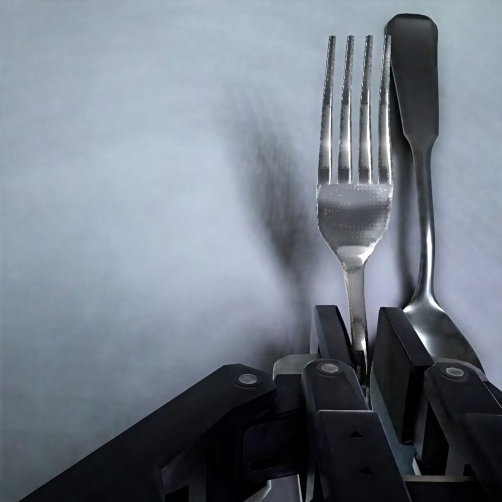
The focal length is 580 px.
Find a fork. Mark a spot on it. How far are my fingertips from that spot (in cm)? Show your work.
Where the fingertips would meet: at (354, 335), depth ≈ 17.2 cm
Fork: at (368, 217), depth ≈ 17.5 cm
Ahead = object depth - fingertip depth = 17.5 - 17.2 = 0.3 cm
Right of the fingertips ≈ 0.5 cm
Down from the fingertips ≈ -3.6 cm
Straight-line distance = √(ahead² + right² + down²) = √(0.3² + 0.5² + (-3.6)²) = 3.6 cm
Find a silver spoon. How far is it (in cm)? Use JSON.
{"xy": [423, 128], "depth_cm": 21.3}
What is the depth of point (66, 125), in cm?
22.0
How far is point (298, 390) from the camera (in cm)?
12.7
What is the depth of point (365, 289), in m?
0.206
